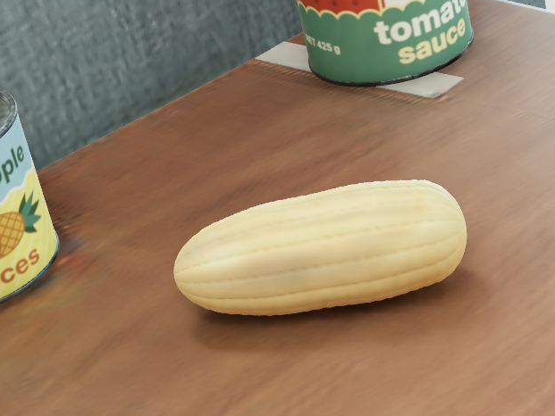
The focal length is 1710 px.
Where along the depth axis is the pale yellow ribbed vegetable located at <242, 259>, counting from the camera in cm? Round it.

50 centimeters.

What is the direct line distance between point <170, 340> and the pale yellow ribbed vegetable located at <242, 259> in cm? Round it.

4 centimeters.

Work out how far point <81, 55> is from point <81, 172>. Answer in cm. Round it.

5 centimeters.

